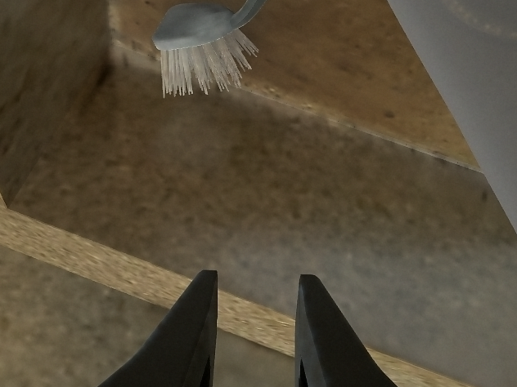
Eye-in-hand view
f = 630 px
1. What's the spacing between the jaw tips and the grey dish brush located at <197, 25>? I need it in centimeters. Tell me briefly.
Looks like 25.9 cm.
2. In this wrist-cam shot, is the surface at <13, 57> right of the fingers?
Nope
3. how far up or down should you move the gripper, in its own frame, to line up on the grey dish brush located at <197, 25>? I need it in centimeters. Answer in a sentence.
It's 3.8 cm down in the gripper's frame.
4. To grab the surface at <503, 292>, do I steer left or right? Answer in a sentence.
It's right for the surface at <503, 292>.
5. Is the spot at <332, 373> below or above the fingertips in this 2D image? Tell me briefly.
The spot at <332, 373> appears below the fingertips in the 2D image.
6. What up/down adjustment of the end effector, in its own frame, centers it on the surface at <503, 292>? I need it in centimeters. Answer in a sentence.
In the gripper's frame, the vertical correction needed to align with the surface at <503, 292> is 18.1 cm down.
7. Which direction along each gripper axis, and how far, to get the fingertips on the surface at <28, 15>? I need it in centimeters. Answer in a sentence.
The TCP reaches the surface at <28, 15> after a tool-frame translation of 12.0 cm left, 2.0 cm down and 21.4 cm forward.
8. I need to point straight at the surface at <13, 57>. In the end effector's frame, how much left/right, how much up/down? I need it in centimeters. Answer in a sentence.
The gripper should go 12.7 cm left and 3.9 cm down.
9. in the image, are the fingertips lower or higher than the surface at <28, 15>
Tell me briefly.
The fingertips are lower in the image.
